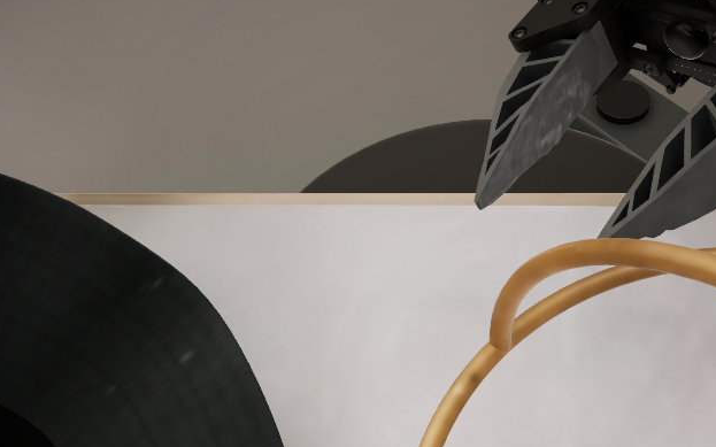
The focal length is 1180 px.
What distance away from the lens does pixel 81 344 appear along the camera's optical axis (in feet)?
1.338

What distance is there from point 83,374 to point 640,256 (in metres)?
0.249

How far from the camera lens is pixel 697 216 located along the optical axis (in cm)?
36.9

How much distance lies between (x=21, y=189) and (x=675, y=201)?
0.204 metres

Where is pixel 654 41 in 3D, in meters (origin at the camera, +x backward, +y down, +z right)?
(-0.422, -0.065, 0.106)

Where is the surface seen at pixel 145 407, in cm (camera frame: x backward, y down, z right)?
(-42.1, 6.5, -7.6)

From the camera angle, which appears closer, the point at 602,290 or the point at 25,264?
the point at 602,290

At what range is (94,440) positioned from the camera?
0.416 meters

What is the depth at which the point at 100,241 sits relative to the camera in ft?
1.310

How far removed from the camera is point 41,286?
1.291 feet

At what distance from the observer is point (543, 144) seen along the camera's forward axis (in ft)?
1.363

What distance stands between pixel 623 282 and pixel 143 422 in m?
0.198

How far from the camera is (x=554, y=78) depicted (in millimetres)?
410

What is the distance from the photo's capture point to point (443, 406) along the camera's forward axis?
0.277 metres

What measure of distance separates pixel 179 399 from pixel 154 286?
1.66 inches

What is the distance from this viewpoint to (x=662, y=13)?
1.317 feet

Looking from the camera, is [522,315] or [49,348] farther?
[49,348]

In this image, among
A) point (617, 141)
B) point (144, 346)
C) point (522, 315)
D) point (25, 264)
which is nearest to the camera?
point (522, 315)

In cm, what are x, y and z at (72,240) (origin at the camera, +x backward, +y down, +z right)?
(-39.3, 0.6, -9.4)

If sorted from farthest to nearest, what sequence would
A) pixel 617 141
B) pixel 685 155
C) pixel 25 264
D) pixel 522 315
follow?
1. pixel 617 141
2. pixel 25 264
3. pixel 685 155
4. pixel 522 315

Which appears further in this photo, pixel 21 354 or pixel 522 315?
pixel 21 354

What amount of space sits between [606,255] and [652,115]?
40.98 inches
